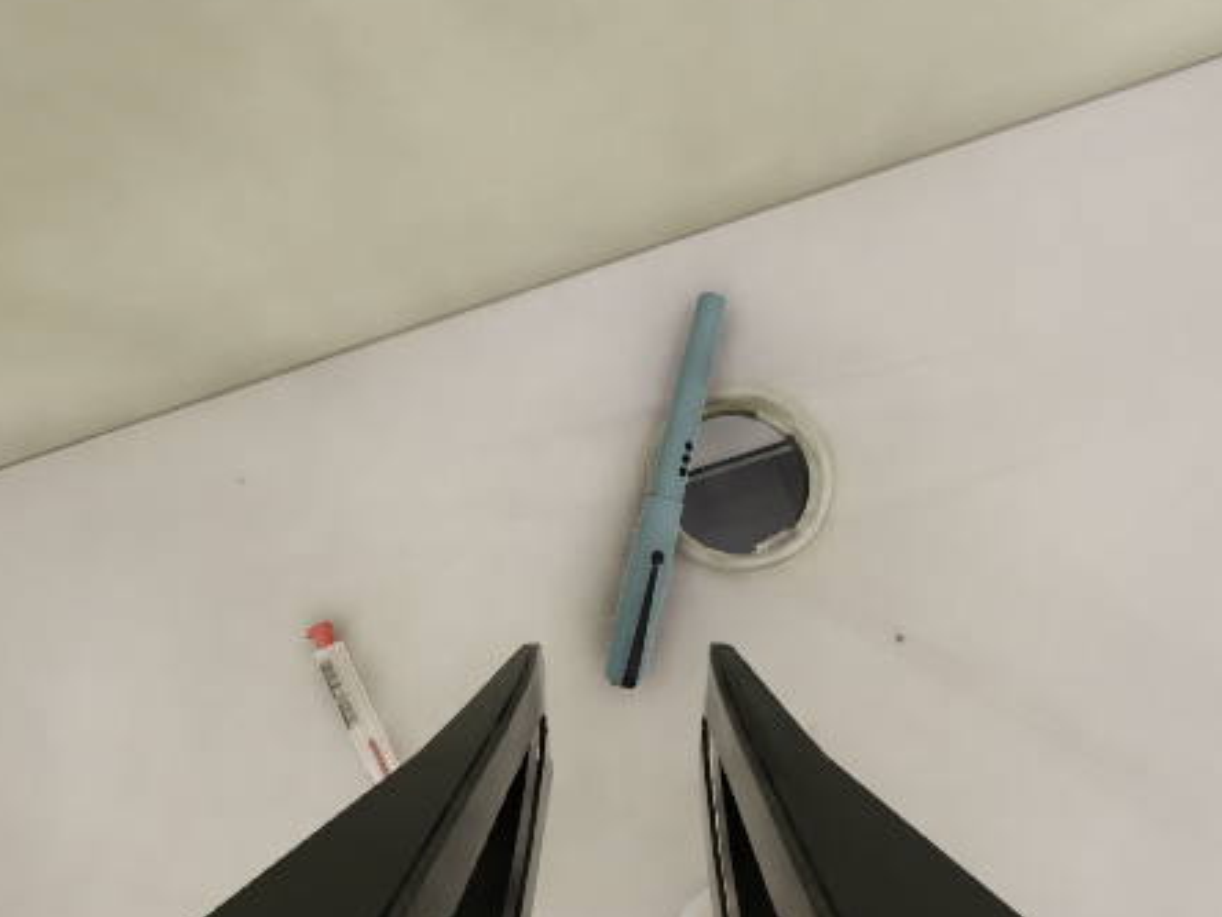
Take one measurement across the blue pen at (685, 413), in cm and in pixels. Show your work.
Actual size: about 7.5 cm
Edges: (665, 495), (715, 294)
Size in the image = sqrt((715 - 665)^2 + (495 - 294)^2) = 207 px
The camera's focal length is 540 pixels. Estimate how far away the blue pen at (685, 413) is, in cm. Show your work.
Depth = focal length * actual size / size in the image = 540 * 7.5 / 207 = 19.6 cm
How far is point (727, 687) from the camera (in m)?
0.080
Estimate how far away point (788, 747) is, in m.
0.064
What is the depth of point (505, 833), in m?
0.080
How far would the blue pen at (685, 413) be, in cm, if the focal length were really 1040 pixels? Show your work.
Depth = focal length * actual size / size in the image = 1040 * 7.5 / 207 = 37.7 cm
